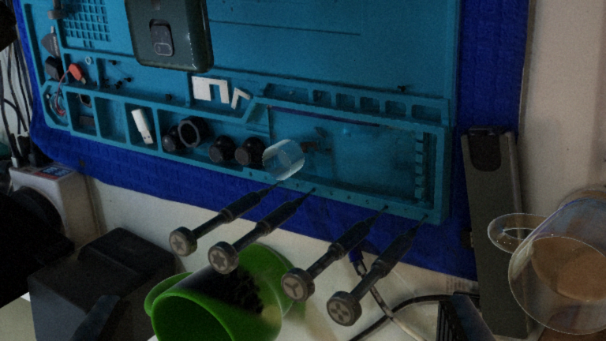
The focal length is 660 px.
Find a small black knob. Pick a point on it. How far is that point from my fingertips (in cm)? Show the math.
Where the fingertips would meet: pixel (286, 309), depth ~ 17.4 cm
Small black knob: pixel (249, 148), depth ~ 52.0 cm
Ahead = object depth - fingertip depth = 52.0 - 17.4 = 34.6 cm
Right of the fingertips ~ -3.8 cm
Down from the fingertips ~ -5.5 cm
Distance = sqrt(ahead**2 + right**2 + down**2) = sqrt(34.6**2 + (-3.8)**2 + (-5.5)**2) = 35.2 cm
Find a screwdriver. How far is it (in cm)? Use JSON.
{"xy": [342, 312], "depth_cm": 36.5}
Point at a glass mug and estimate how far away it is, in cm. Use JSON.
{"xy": [571, 253], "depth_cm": 36.5}
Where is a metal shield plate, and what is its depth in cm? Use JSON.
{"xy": [201, 93], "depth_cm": 53.8}
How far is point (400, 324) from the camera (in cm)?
49.3
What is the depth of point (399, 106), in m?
0.443
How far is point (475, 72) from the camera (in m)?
0.404
